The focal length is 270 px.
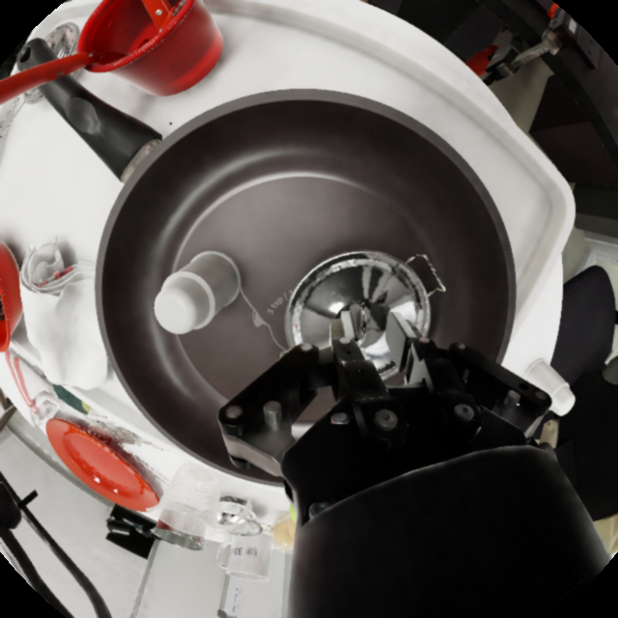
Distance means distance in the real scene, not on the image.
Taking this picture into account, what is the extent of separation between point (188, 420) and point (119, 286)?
13.8 centimetres

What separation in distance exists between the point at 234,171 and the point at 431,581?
0.697ft

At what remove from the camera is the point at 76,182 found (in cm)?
17.2

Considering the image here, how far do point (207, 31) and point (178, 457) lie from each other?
17.93 inches

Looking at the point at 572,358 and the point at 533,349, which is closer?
the point at 533,349

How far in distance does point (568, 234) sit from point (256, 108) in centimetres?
27.2

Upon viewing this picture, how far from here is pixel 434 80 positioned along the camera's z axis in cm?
13.3

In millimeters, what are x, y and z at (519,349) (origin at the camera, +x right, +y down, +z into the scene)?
(235, 45, 238)

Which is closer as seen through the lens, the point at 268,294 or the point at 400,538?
the point at 400,538

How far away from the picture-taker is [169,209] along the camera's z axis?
0.563 ft

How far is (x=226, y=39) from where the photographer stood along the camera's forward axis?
0.434 ft

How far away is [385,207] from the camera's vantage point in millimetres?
183

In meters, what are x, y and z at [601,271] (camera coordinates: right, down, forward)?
(0.872, -0.111, 0.461)

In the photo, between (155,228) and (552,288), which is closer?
(155,228)

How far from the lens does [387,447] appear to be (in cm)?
6.5

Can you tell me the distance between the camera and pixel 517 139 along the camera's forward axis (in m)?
0.138

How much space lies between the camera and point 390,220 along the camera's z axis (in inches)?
7.36
